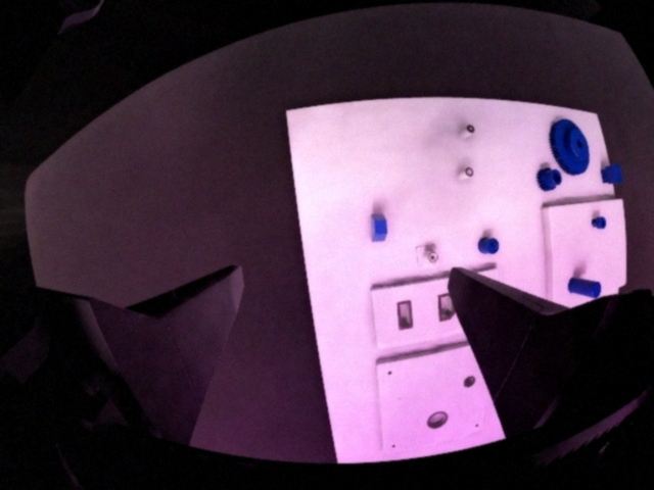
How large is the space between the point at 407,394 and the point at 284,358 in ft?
0.38

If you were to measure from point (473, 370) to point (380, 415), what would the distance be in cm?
9.6

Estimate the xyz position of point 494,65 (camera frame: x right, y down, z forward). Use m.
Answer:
(0.179, -0.192, 0.220)

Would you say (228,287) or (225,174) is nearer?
(228,287)

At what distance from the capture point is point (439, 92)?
8.81 inches

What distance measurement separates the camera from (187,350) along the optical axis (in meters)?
0.07

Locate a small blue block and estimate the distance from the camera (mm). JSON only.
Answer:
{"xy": [376, 228], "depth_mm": 198}

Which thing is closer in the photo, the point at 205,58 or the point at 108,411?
the point at 108,411

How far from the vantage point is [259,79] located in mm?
228

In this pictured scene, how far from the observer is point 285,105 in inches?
9.00

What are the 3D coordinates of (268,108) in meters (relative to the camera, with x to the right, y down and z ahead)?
(-0.053, -0.123, 0.229)

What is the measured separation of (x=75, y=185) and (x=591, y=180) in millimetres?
610

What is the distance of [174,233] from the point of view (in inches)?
9.27

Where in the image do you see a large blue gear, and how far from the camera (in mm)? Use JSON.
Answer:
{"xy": [566, 140], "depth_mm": 200}

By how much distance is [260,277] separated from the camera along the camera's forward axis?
0.23 m

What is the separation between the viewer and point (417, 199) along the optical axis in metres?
0.22

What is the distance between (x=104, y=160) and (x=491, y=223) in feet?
1.32

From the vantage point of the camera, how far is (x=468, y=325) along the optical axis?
0.09 meters

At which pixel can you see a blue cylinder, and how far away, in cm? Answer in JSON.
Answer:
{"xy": [574, 283], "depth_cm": 19.7}
